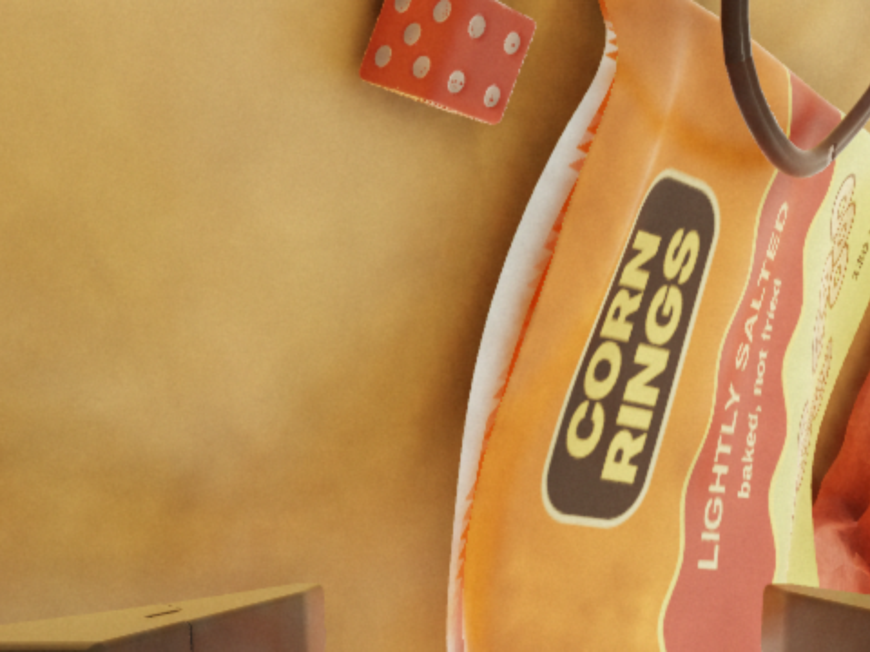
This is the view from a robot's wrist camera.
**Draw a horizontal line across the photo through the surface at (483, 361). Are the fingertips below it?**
Yes.

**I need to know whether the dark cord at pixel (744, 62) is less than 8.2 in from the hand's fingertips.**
Yes.

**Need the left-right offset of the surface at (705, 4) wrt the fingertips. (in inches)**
Should be 1.1 in right.

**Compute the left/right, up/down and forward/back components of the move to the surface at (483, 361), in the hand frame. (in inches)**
Estimate: 0.3 in left, 1.3 in up and 0.5 in forward.

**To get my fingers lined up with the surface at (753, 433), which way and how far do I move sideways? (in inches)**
Roughly 1.6 in right for the surface at (753, 433).

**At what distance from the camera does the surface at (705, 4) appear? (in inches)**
Approximately 8.4 in.

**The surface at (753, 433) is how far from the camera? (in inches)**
Roughly 9.1 in.

